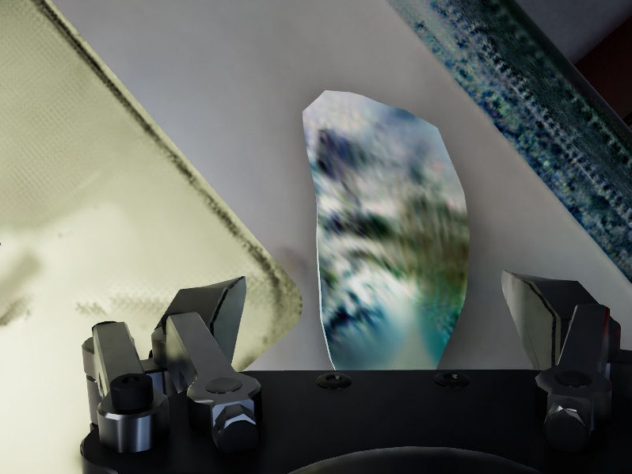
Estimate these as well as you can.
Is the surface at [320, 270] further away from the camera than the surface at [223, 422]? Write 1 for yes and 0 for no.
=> 1
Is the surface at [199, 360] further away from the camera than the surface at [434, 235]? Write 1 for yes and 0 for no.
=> 0
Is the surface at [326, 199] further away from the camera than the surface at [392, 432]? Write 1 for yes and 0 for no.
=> 1
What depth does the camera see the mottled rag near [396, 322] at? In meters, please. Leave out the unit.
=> 0.255
